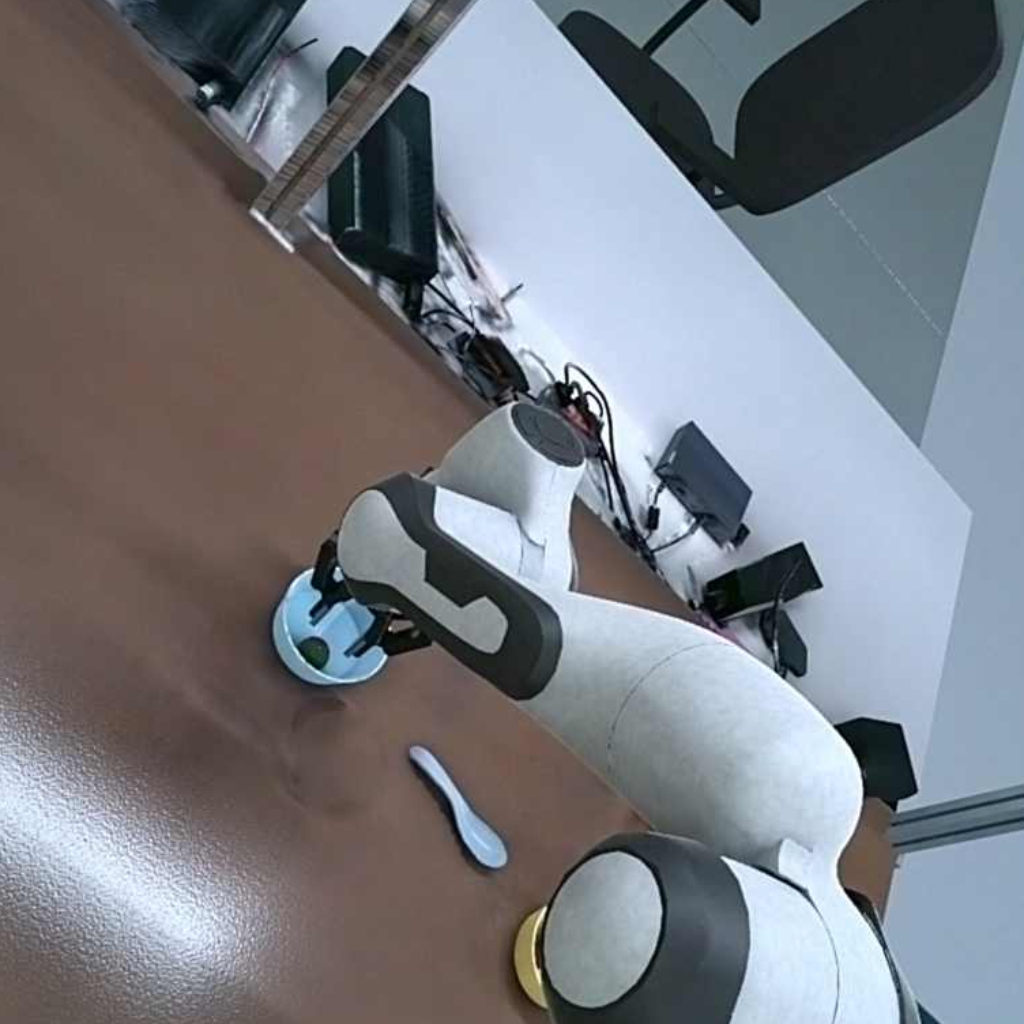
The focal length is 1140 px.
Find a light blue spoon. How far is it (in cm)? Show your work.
Pixel: (465, 819)
Endpoints: (409, 751), (501, 865)
Apparent size = √((501 - 409)² + (865 - 751)²) = 146 px
Actual size ≈ 15.0 cm
Depth = focal length × actual size / apparent size = 1140 × 15.0 / 146 = 117.1 cm
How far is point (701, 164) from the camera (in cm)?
207.4
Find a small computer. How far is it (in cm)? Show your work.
Pixel: (688, 471)
Endpoints: (669, 442), (740, 523)
Apparent size = √((740 - 669)² + (523 - 442)²) = 108 px
Actual size ≈ 15.4 cm
Depth = focal length × actual size / apparent size = 1140 × 15.4 / 108 = 162.6 cm
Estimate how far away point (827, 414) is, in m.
1.95
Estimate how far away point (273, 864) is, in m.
1.03
